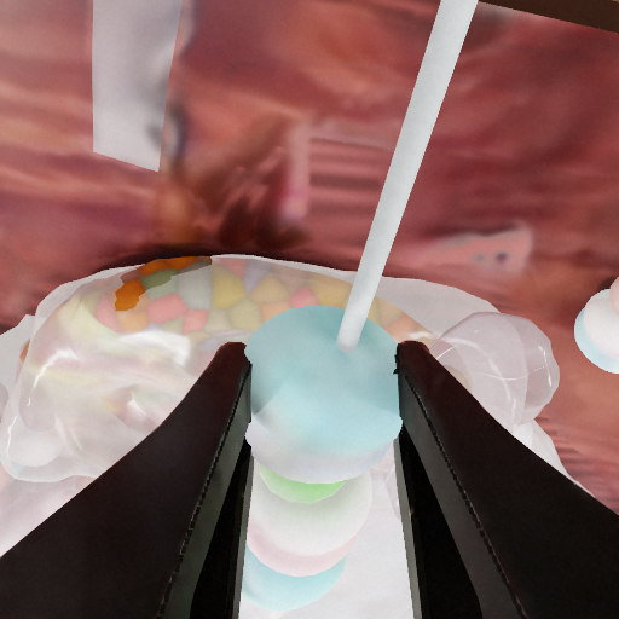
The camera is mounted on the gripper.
Checking: how far is the surface at (x=445, y=490) from my camera right now? (Unit: inches) Return JSON.
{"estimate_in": 3.1}
Checking: how far is the surface at (x=544, y=544) from my camera right now? (Unit: inches) Return JSON.
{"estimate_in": 2.4}
Checking: how far is the surface at (x=422, y=397) from my camera right now? (Unit: inches) Return JSON.
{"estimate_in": 3.7}
Checking: how far is the surface at (x=290, y=589) from my camera right now? (Unit: inches) Return JSON.
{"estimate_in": 6.2}
Checking: how far is the surface at (x=265, y=571) from my camera right now? (Unit: inches) Return JSON.
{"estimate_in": 6.2}
Checking: how far is the surface at (x=249, y=595) from my camera right now? (Unit: inches) Return JSON.
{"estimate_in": 6.4}
Less than 1.2 in between the lens and the surface at (x=184, y=480)? Return JSON.
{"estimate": false}
